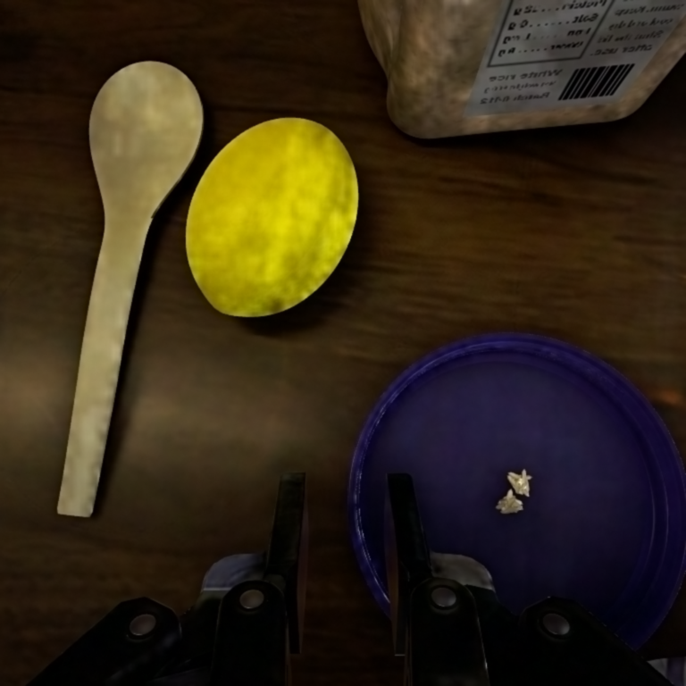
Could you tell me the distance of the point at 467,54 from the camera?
0.160 meters

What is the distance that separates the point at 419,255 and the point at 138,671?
0.142 m

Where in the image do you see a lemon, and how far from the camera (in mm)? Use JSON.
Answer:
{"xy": [296, 179], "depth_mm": 153}

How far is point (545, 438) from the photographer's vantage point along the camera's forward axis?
181 mm

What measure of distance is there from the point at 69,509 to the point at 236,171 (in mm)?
109

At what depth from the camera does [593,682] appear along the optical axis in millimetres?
92

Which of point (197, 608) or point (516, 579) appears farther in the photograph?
point (516, 579)

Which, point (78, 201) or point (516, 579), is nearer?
point (516, 579)

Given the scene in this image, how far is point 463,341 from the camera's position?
17.3 cm

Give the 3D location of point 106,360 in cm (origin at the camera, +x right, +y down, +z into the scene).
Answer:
(-7.2, 0.5, 18.0)

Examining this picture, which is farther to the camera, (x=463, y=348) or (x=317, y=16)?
(x=317, y=16)

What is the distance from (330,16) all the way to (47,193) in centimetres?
11.8

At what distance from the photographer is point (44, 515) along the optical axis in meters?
0.177

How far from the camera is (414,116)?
189 mm

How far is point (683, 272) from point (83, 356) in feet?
0.634

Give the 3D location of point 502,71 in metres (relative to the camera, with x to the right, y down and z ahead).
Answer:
(0.045, -0.077, 0.169)

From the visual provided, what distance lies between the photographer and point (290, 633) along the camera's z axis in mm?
119

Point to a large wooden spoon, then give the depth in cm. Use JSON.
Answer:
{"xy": [165, 138], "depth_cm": 20.2}

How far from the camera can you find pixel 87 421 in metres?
0.178
